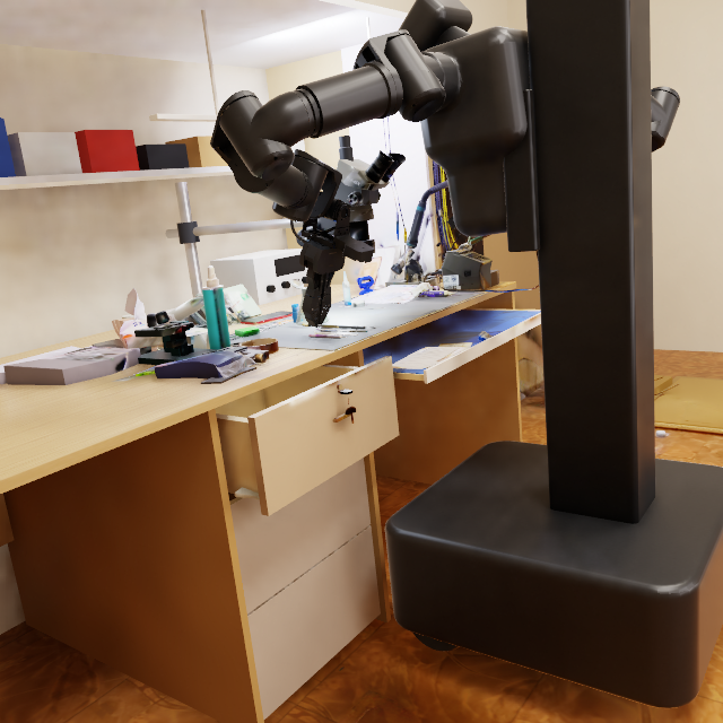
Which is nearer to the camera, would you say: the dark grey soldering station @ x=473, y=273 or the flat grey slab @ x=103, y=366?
the flat grey slab

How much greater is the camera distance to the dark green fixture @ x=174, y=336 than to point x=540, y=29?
0.23 meters

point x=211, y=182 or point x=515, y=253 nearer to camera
point x=211, y=182

